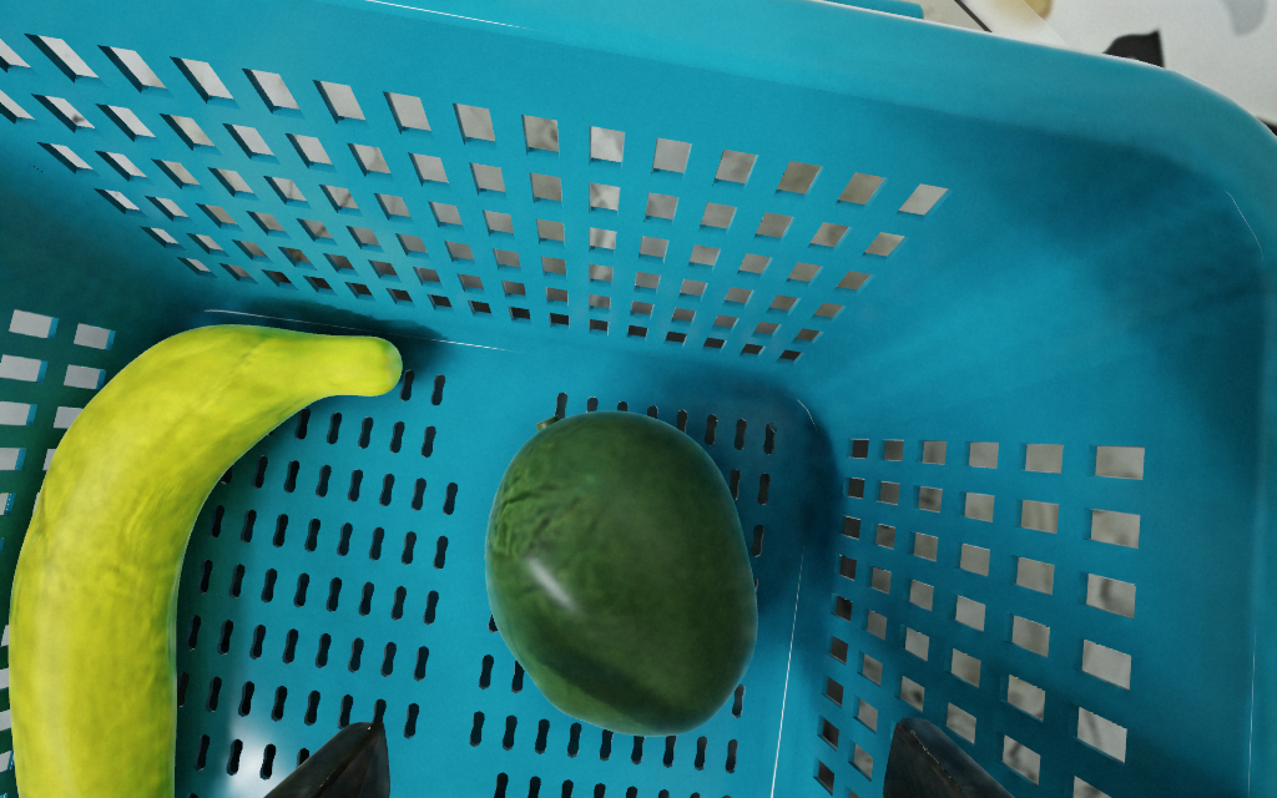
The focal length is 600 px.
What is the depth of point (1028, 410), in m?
0.113
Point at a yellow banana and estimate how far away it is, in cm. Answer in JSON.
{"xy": [115, 691], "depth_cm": 13.8}
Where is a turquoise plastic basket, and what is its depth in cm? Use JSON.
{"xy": [1149, 256], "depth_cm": 9.2}
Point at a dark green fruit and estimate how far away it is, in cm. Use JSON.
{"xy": [580, 605], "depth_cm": 11.5}
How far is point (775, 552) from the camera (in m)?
0.176
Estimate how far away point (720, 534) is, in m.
0.128
